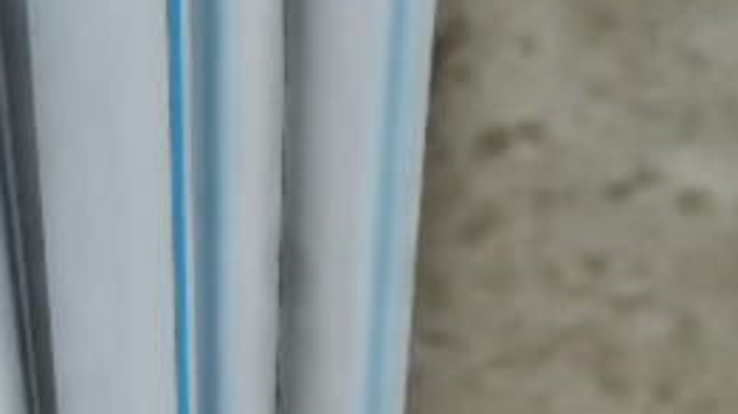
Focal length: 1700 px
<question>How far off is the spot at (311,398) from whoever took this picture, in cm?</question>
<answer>21.3</answer>
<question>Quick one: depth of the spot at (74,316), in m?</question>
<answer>0.188</answer>
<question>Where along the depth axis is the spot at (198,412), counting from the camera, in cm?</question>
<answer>21.2</answer>
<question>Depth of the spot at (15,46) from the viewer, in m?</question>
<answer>0.186</answer>
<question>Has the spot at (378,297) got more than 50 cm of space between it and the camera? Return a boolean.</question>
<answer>False</answer>
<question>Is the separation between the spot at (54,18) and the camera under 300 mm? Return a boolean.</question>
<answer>True</answer>
